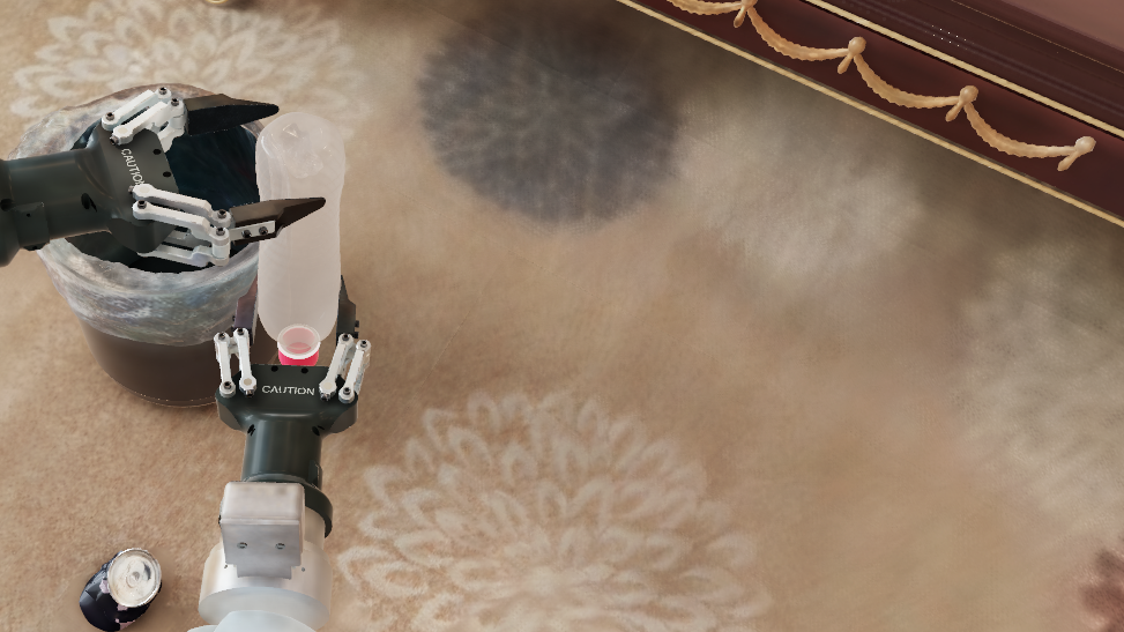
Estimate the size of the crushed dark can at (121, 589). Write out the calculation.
True size ≈ 9.5 cm
Endpoints: (89, 622), (154, 557)
Apparent size = √((154 - 89)² + (622 - 557)²) = 92 px
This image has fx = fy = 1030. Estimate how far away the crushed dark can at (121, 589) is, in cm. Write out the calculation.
Depth = focal length × true size / apparent size = 1030 × 9.5 / 92 = 106.4 cm
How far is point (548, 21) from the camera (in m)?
1.501
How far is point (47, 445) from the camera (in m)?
1.108
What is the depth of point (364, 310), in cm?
122.9
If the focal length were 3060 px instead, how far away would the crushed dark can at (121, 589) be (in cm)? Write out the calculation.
Depth = focal length × true size / apparent size = 3060 × 9.5 / 92 = 316.0 cm
